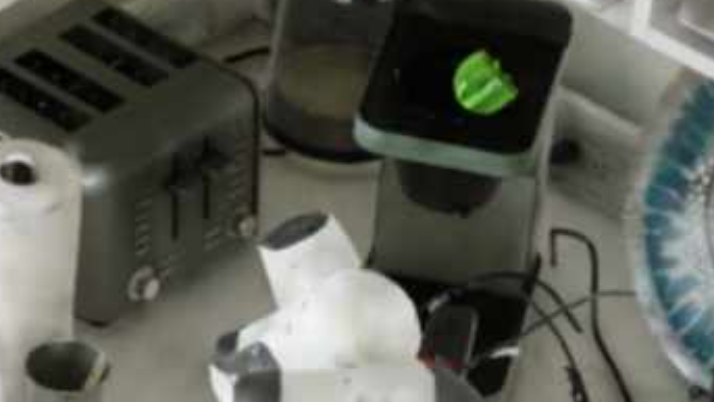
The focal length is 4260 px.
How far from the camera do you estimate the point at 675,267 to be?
14.158 feet

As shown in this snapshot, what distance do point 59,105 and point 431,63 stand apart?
0.404 meters

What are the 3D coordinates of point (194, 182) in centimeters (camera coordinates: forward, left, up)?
(426.0, 16.3, 1.9)

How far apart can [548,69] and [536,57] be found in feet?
0.065

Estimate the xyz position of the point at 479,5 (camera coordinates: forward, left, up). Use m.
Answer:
(4.208, -0.121, 0.193)

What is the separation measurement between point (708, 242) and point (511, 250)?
7.85 inches

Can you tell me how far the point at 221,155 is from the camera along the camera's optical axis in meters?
4.302

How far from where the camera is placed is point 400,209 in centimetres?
430.4

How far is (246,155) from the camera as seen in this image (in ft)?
14.301

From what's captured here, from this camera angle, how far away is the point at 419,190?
4114 millimetres

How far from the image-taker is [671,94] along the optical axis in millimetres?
4309

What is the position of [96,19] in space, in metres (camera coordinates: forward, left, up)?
(4.412, 0.270, 0.188)

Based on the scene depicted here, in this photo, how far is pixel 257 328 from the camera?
12.582 feet

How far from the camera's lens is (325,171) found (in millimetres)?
4546

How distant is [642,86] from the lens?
4.458 meters

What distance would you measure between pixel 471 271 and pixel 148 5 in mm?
534
